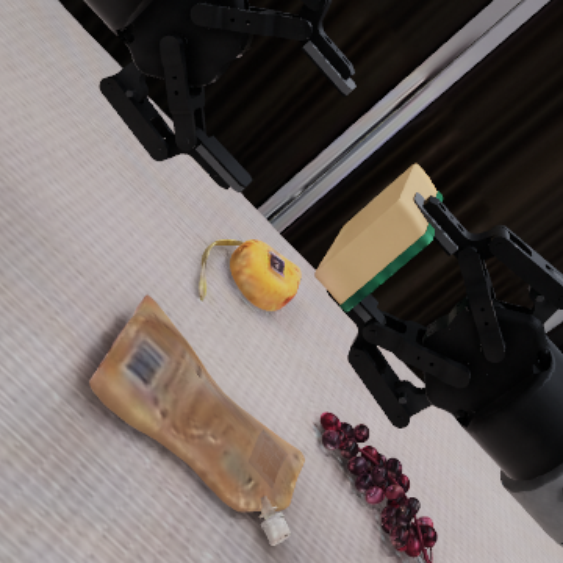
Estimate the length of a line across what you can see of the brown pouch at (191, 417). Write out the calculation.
Physical span ≈ 18.0 cm
Edge pixels: (115, 338), (281, 509)
Apparent span = √((281 - 115)² + (509 - 338)²) = 238 px
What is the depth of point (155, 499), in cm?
55.0
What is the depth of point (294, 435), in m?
0.74
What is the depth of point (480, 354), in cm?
49.3
